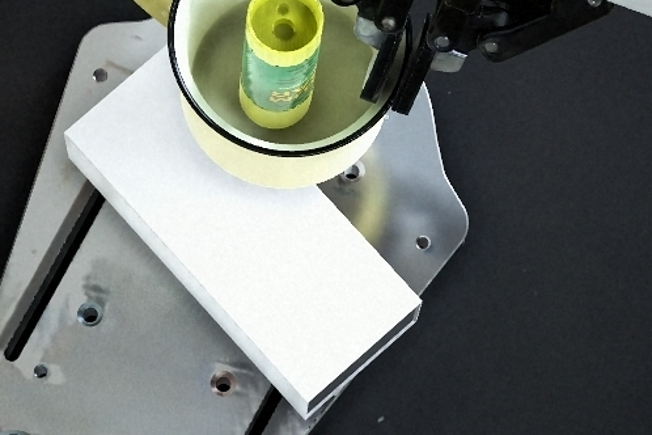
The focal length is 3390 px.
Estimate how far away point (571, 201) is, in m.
1.486
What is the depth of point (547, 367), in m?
1.468
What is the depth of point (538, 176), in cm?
148.8
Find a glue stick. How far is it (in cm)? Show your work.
Position in the image: (275, 81)
Edges: (243, 42), (319, 50)
Span in pixels = √((319 - 243)² + (50 - 42)²) = 76 px
Real span ≈ 2.9 cm
Depth = focal length × real span / span in pixels = 3390 × 2.9 / 76 = 129.4 cm
